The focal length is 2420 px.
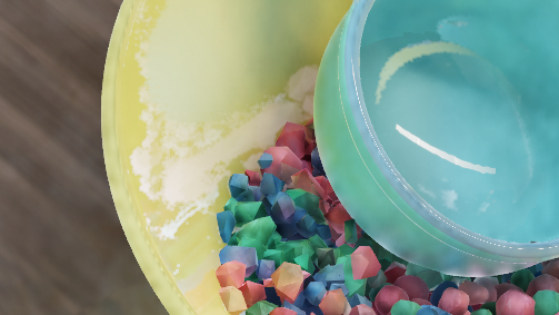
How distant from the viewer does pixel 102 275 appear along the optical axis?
469 mm

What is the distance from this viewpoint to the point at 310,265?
434 millimetres

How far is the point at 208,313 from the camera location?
1.305 feet

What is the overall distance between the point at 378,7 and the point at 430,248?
51mm

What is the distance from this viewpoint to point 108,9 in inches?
20.22

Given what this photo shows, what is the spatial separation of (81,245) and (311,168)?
4.8 centimetres

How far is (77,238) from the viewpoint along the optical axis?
47.5cm

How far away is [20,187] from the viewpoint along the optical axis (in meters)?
0.48

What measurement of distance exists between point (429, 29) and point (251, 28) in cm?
3.6

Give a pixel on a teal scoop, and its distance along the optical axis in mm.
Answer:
(439, 135), 466 mm

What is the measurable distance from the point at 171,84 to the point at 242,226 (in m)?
0.03

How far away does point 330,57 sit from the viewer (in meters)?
0.43

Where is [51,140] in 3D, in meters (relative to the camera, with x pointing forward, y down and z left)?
(0.490, -0.003, 0.046)

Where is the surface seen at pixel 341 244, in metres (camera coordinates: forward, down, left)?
(0.443, 0.016, -0.011)

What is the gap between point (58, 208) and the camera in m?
0.48
